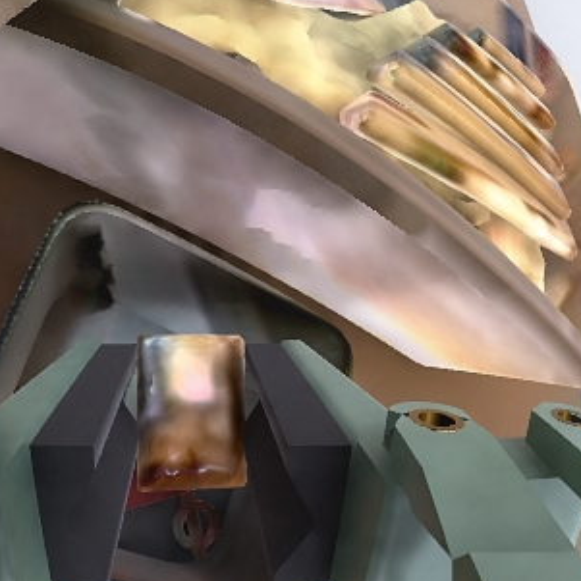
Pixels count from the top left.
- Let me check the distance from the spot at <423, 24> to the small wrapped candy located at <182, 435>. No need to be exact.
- about 20 cm
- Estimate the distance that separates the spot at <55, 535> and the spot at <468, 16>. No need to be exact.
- about 27 cm
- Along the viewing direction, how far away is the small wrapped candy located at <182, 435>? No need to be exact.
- about 9 cm
